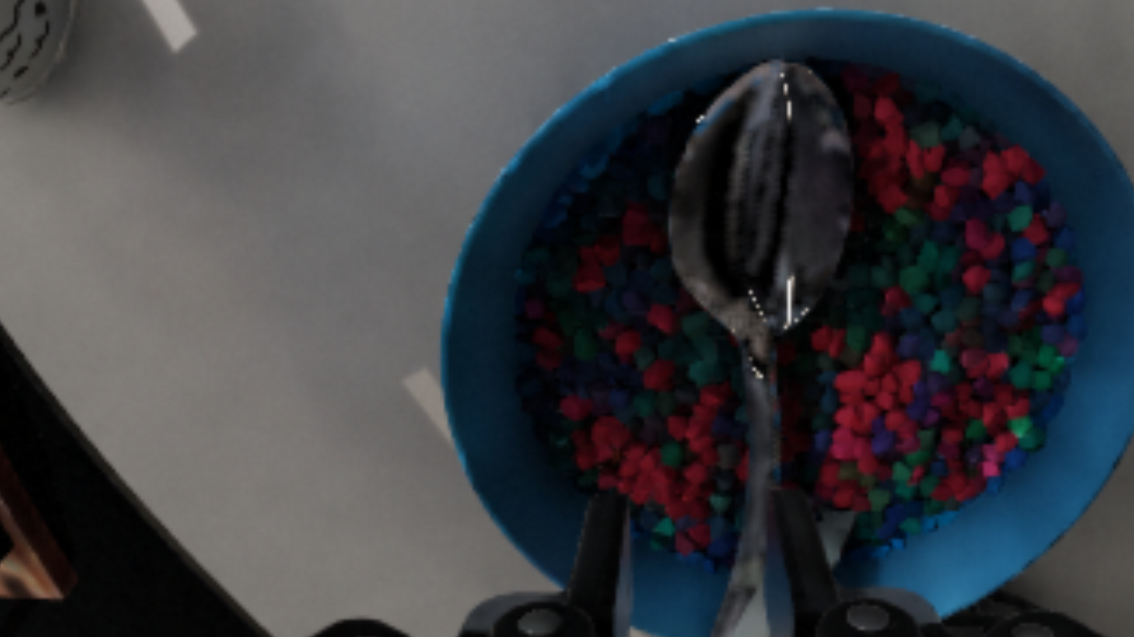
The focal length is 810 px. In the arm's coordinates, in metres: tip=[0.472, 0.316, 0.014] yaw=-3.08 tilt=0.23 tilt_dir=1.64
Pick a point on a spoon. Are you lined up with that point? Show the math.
Spoon: pixel (764, 246)
Spot straight below the gripper: (691, 325)
Gap right in the picture ≈ 0.017 m
Gap up in the picture ≈ 0.020 m
Picture right, in the arm's axes = (cos(yaw), sin(yaw)) = (cos(-3.08), sin(-3.08)) = (-0.998, -0.062)
Picture up, in the arm's axes = (-sin(yaw), cos(yaw)) = (0.062, -0.998)
Move = gap right · picture right + gap up · picture up = 0.017 · (-0.998, -0.062) + 0.020 · (0.062, -0.998) = (-0.016, -0.021) m
Goal = tip + move = (0.472, 0.316) + (-0.016, -0.021) = (0.456, 0.295) m
Length of the move = √((-0.016)² + (-0.021)²) = 0.026 m
Lined up (within 0.02 m)? 0.026 ≥ 0.02, so no
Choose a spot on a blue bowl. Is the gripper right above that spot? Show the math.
Blue bowl: pixel (985, 554)
Spot straight below the gripper: (691, 325)
Gap right in the picture ≈ 0.086 m
Gap up in the picture ≈ -0.066 m
Picture right, in the arm's axes = (cos(yaw), sin(yaw)) = (cos(-3.08), sin(-3.08)) = (-0.998, -0.062)
Picture up, in the arm's axes = (-sin(yaw), cos(yaw)) = (0.062, -0.998)
Move = gap right · picture right + gap up · picture up = 0.086 · (-0.998, -0.062) + (-0.066) · (0.062, -0.998) = (-0.090, 0.061) m
Goal = tip + move = (0.472, 0.316) + (-0.090, 0.061) = (0.382, 0.377) m
Length of the move = √((-0.090)² + 0.061²) = 0.109 m
Lined up (within 0.02 m)? 0.109 ≥ 0.02, so no
